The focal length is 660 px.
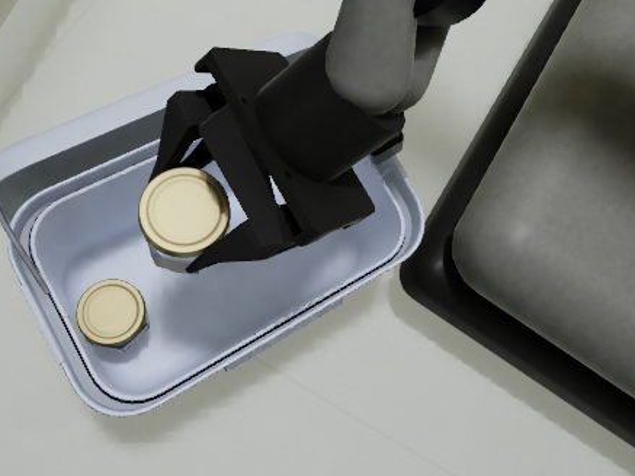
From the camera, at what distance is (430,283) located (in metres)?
0.51

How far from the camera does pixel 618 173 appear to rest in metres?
0.45

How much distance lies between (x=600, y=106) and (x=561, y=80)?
1.44 inches

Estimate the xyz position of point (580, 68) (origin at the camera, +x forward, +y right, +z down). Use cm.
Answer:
(48.0, 19.8, -12.9)

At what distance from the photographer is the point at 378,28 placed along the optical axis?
0.25 meters

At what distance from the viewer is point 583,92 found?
46.9 cm

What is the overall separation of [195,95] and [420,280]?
256 mm

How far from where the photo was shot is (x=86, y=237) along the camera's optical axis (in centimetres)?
51.5

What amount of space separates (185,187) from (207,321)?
0.24m

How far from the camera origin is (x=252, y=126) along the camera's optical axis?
296 mm

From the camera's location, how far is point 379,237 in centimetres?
52.1

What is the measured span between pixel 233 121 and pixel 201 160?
74 millimetres

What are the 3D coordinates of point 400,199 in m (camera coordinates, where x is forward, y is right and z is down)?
(0.478, 0.061, -0.030)

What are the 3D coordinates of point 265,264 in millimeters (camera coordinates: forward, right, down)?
(580, -45, 21)

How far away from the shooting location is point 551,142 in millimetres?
455

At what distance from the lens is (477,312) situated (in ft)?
1.67
